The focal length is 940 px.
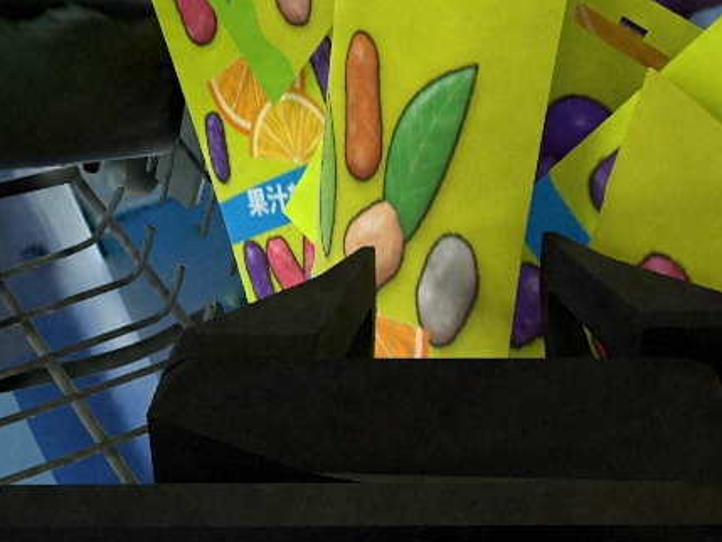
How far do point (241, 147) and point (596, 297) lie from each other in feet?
0.670

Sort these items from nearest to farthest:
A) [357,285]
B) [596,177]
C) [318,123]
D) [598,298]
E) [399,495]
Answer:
1. [399,495]
2. [598,298]
3. [357,285]
4. [596,177]
5. [318,123]

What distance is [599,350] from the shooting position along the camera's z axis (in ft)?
0.615

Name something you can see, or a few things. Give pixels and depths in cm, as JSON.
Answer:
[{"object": "grey wire shopping cart", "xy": [143, 175], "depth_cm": 47.1}]

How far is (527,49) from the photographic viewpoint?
0.176 m

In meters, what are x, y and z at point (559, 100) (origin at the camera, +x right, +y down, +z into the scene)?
(0.042, -0.036, 0.194)

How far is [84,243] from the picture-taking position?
0.429 meters

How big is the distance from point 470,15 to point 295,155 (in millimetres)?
128

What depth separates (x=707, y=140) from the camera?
0.154 meters

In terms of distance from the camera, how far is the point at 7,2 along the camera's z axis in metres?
0.327

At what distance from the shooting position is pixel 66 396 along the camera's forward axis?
376 mm

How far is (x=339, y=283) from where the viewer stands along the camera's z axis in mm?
157

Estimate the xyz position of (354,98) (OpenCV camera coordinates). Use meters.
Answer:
(-0.002, -0.042, 0.229)

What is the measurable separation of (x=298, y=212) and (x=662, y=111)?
0.161m

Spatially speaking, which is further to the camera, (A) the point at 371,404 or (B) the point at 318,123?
(B) the point at 318,123

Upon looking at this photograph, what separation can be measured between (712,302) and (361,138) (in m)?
0.119

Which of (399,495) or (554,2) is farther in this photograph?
(554,2)

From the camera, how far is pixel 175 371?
121 mm
